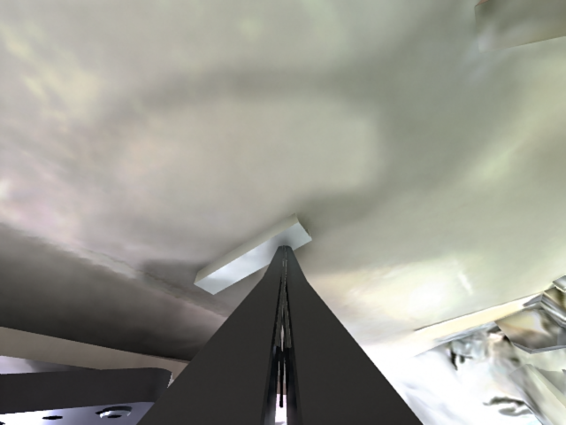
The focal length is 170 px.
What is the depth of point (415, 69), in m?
0.066
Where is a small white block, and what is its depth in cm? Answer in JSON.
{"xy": [247, 263], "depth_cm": 10.0}
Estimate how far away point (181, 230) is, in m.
0.092
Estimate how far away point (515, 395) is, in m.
0.253
